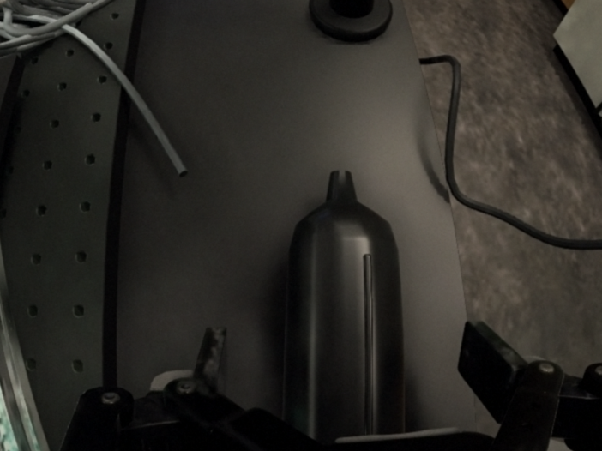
Q1. Tell me the distance between pixel <52, 286> and pixel <394, 23>. In cm, please. Leave out the unit.
A1. 24.2

Q2. Tell me the distance between pixel <160, 19> and pixel <327, 439>. In cm, please. Leave out the unit.
A2. 25.5

Q3. Tell me the distance between pixel <480, 114> and pixel <131, 160>. In cm, please. Leave out the unit.
A3. 121.9

Q4. Can you tell me whether pixel <188, 272> or pixel <480, 114> is closer to the camera?
A4. pixel <188, 272>

Q5. Pick the farther one: pixel <52, 286> or pixel <160, 19>.
A5. pixel <160, 19>

Q6. Tell me the distance from the camera to pixel <131, 160>. In cm, please. Leave out the unit.
A6. 22.7

Q7. Could you figure out which of pixel <327, 439> and pixel <394, 23> is farther away?
A7. pixel <394, 23>

